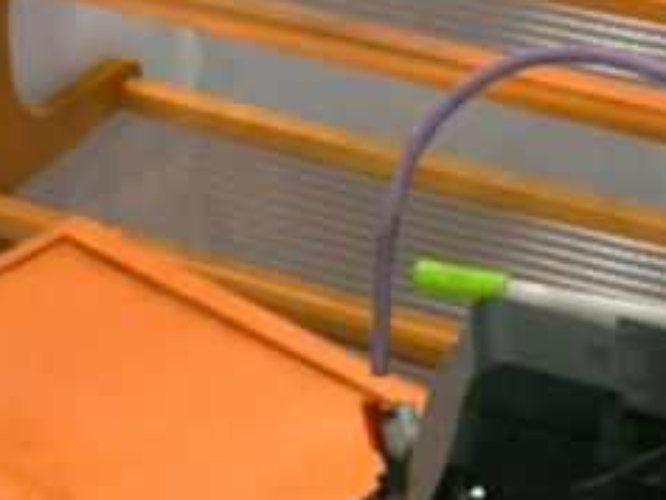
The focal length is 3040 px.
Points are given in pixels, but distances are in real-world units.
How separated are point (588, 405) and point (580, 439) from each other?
0.01 meters

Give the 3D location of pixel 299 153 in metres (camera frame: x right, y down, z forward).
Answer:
(-0.016, -0.047, 1.481)

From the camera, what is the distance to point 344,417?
46.01 inches

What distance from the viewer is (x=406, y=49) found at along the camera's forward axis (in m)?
1.25

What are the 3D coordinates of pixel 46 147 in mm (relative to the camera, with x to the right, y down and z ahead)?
(-139, -50, 1472)

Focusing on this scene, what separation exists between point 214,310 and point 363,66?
125 mm

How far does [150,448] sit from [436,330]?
20.9cm

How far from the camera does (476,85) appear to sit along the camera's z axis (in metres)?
1.02

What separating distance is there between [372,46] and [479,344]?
0.36 m

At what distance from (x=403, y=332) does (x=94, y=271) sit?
148 mm

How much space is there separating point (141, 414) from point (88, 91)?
1.164 ft

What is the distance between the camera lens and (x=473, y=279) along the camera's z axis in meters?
1.35

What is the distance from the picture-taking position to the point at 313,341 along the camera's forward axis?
1207 mm

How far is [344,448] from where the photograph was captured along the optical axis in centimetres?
115.1

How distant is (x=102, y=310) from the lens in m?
1.24

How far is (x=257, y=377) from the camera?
1193mm

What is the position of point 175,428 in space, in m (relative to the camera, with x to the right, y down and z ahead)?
(-0.060, 0.068, 1.164)

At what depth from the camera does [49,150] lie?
147.5 cm
